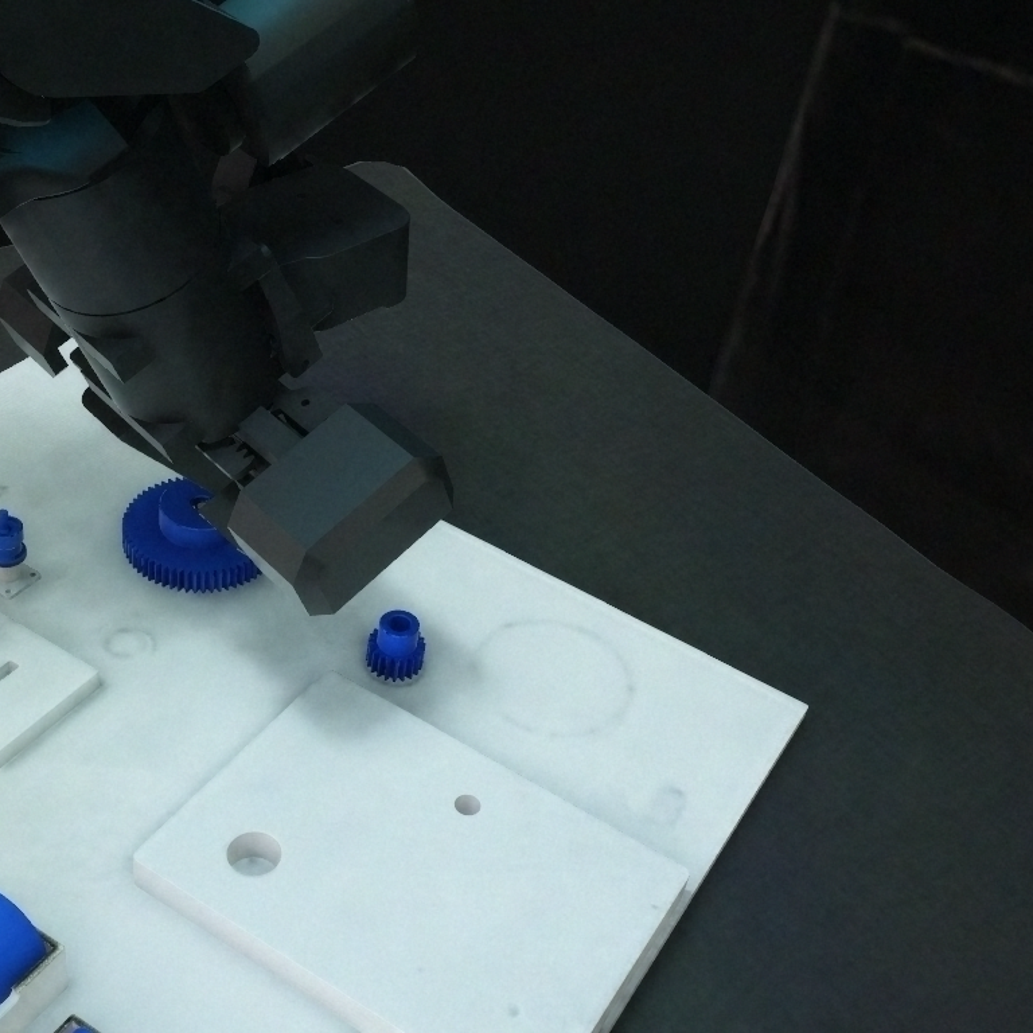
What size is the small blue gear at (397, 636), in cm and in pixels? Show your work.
Real size: about 2.6 cm
Edges: (391, 678), (401, 610)
Apparent size = sqrt((401 - 391)^2 + (678 - 610)^2) = 69 px
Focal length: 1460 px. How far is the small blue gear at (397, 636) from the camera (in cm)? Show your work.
Distance = focal length * real size / apparent size = 1460 * 2.6 / 69 = 55.0 cm
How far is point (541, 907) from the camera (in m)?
0.467
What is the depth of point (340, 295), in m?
0.476
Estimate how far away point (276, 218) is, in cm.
47.5
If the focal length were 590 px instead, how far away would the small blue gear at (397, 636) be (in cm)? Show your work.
Distance = focal length * real size / apparent size = 590 * 2.6 / 69 = 22.2 cm
